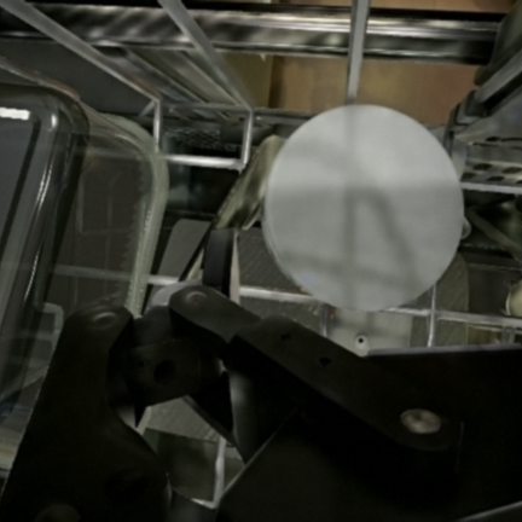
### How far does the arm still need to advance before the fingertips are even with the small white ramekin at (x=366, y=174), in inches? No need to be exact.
roughly 1 inch

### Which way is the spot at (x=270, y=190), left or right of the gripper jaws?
left

